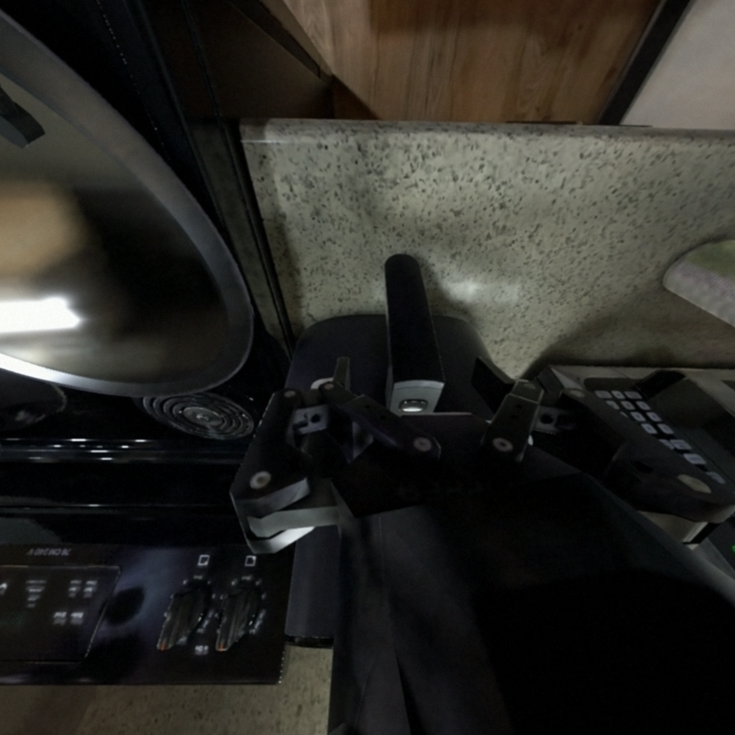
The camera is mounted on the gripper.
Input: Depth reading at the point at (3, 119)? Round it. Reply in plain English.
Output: Its depth is about 2 inches.
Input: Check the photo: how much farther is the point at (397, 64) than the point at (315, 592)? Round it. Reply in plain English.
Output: The point at (397, 64) is 16 inches farther back.
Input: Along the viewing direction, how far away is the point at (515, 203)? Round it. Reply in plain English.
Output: The depth is 8 inches.
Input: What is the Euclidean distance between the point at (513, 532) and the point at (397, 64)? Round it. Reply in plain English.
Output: I'd say 44 inches.
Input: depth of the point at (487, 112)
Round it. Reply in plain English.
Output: Somewhere near 29 inches.
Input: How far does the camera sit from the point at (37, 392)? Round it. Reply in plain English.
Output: The point at (37, 392) sits about 12 inches away.
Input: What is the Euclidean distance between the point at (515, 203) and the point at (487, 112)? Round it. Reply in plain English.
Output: approx 36 inches
